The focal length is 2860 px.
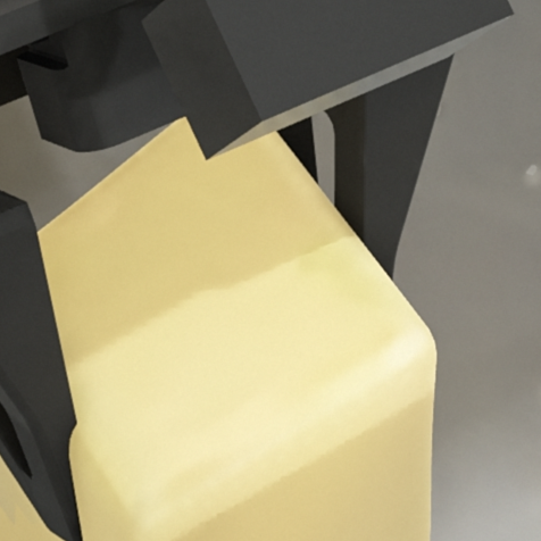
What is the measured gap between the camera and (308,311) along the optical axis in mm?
487

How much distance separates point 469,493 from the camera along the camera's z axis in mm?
604

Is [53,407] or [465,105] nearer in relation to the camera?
[53,407]

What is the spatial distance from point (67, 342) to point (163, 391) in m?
0.020

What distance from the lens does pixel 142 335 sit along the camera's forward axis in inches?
19.20

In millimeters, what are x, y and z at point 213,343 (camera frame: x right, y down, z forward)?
(-10, 12, 485)

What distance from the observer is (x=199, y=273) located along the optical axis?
49.4 centimetres

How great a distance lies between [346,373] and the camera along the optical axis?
1.571ft

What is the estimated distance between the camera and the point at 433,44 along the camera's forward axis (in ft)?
1.302

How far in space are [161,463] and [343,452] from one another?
0.109 feet

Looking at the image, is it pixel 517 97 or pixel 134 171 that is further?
pixel 517 97

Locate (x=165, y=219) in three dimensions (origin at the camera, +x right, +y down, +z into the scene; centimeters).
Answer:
(-1.8, -0.9, 50.2)

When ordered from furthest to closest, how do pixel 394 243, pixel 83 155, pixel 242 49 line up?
pixel 83 155 > pixel 394 243 > pixel 242 49

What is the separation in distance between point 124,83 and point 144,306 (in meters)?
0.051

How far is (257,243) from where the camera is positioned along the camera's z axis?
0.497 metres

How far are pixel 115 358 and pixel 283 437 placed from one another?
1.30 inches

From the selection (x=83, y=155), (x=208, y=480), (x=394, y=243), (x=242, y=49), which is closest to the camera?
(x=242, y=49)

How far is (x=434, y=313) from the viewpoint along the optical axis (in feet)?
2.071

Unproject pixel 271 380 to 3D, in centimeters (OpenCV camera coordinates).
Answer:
(0.0, 1.8, 47.9)

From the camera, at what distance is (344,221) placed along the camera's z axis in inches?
19.73

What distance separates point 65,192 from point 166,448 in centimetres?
18.9
